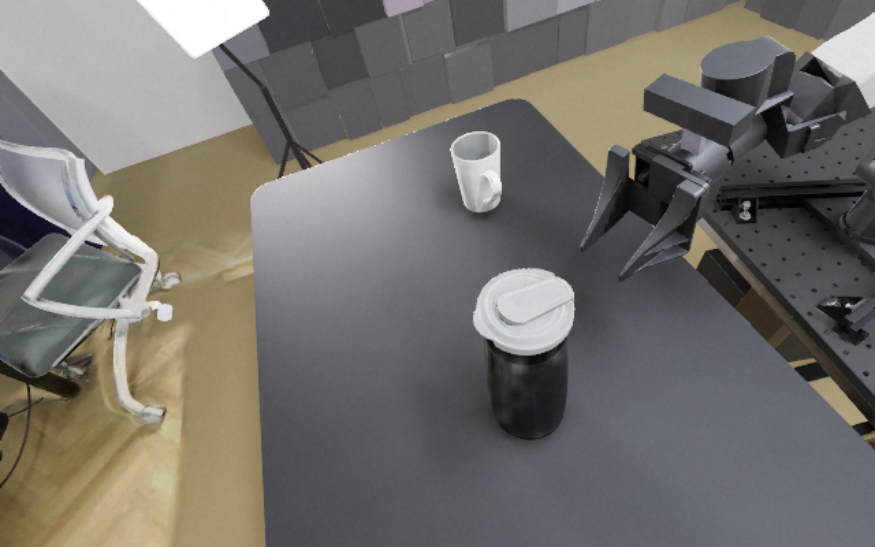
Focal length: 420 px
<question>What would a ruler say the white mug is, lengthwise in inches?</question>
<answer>5.6</answer>
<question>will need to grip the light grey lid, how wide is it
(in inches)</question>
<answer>3.4</answer>
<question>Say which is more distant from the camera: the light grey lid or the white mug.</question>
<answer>white mug</answer>
